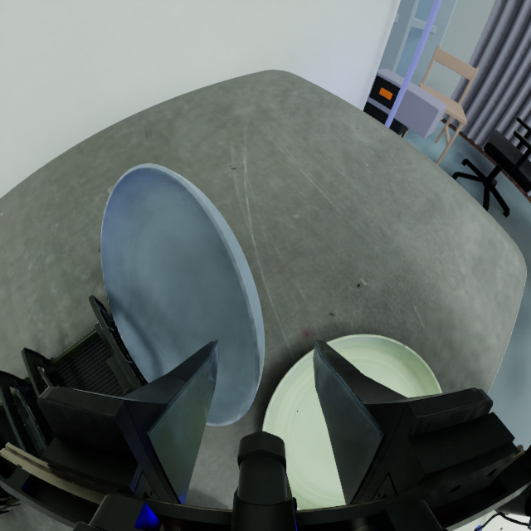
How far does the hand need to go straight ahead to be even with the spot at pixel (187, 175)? 28 centimeters
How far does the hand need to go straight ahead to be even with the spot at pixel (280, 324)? 14 centimeters
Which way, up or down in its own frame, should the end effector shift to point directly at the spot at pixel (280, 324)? down
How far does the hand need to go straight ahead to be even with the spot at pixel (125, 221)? 11 centimeters
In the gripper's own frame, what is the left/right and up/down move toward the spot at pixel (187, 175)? left: 11 centimeters; up: 10 centimeters
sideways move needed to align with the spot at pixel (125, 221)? left: 12 centimeters
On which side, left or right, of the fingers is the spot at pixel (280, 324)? right
